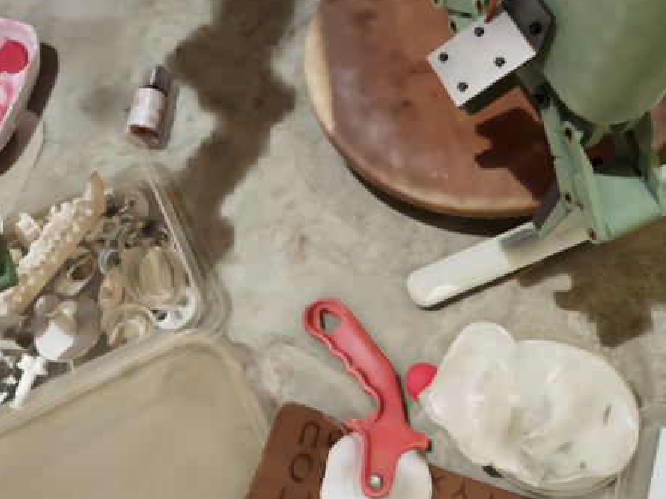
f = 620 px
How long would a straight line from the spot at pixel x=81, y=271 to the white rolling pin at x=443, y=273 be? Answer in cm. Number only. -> 27.9
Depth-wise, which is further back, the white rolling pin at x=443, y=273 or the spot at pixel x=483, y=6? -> white rolling pin at x=443, y=273
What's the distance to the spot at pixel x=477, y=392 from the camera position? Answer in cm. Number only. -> 36.0
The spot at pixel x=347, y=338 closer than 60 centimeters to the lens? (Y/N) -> Y
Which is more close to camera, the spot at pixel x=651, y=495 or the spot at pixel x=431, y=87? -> spot at pixel x=651, y=495
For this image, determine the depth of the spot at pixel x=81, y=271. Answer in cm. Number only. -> 47.7
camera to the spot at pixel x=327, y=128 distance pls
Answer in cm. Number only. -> 45.9
